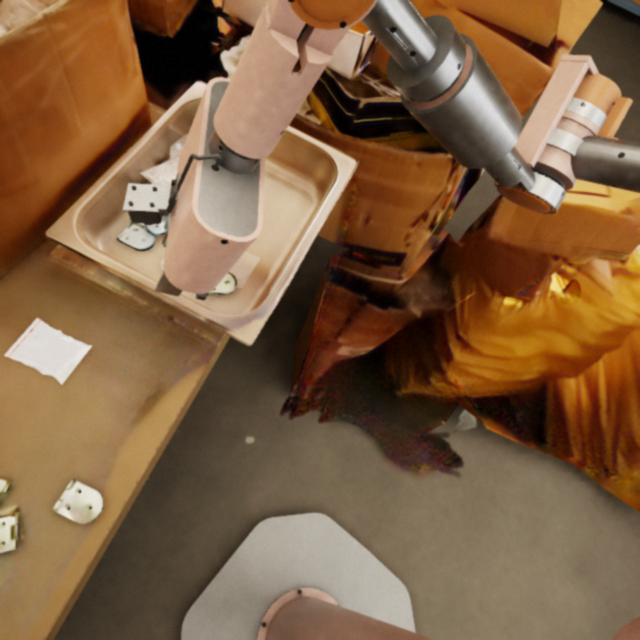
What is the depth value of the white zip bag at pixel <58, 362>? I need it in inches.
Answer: 20.9
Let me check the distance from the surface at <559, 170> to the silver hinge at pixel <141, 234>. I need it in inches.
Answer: 19.4
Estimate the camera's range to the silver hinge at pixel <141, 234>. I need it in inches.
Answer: 24.5
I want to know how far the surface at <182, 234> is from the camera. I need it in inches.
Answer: 12.6
